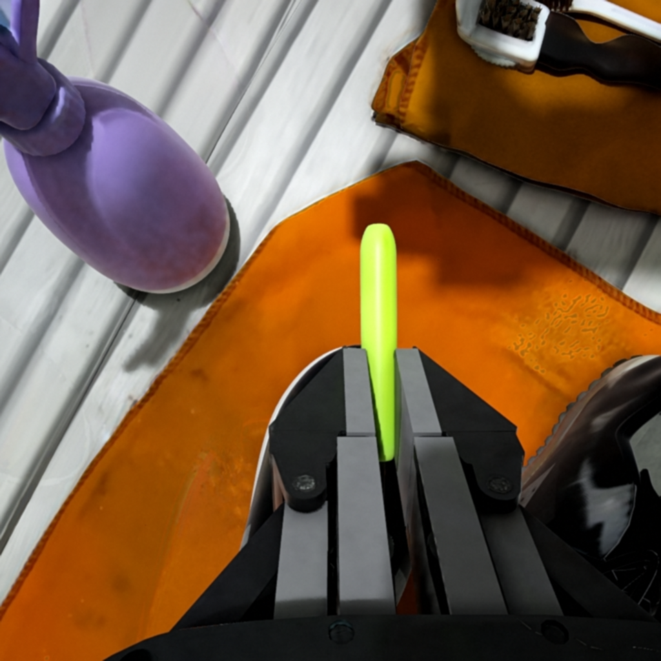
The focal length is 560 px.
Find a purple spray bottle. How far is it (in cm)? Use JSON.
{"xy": [163, 229], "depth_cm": 25.3}
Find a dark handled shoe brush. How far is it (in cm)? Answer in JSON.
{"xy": [519, 32], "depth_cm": 32.9}
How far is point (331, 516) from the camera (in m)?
0.123
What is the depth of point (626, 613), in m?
0.085
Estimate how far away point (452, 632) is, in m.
0.063
